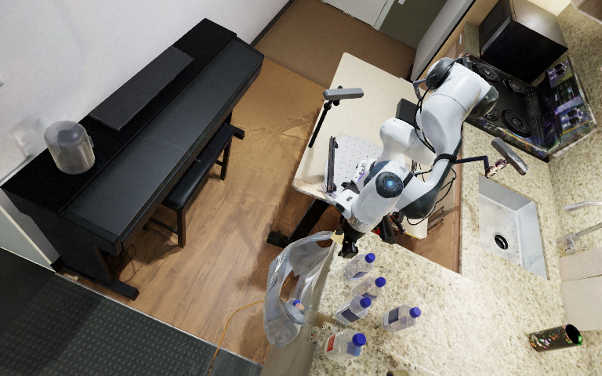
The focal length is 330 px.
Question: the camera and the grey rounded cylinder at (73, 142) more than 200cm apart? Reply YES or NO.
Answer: NO.

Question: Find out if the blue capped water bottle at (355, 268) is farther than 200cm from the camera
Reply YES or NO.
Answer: NO.

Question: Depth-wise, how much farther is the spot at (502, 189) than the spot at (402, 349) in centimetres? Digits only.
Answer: 74

